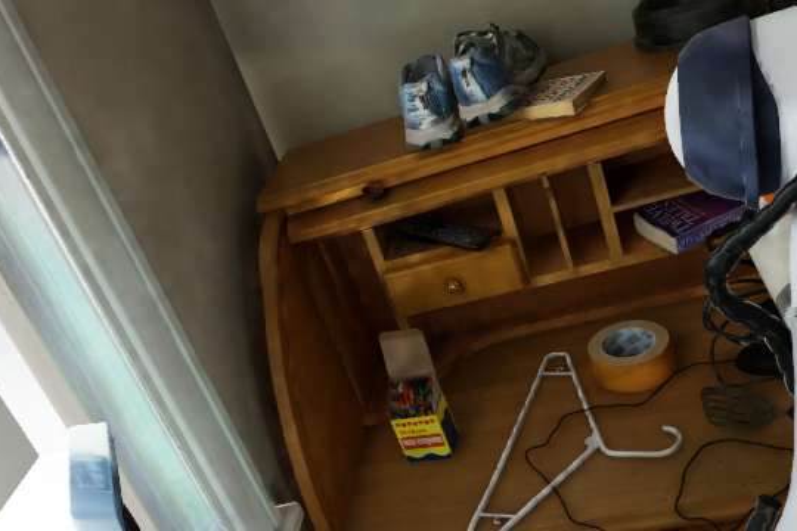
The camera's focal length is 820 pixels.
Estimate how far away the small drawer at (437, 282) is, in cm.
128.2
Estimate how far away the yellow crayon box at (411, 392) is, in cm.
123.0
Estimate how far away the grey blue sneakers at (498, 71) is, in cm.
109.0
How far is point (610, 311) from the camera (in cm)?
138.2
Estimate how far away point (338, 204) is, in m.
1.234
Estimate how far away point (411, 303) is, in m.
1.306
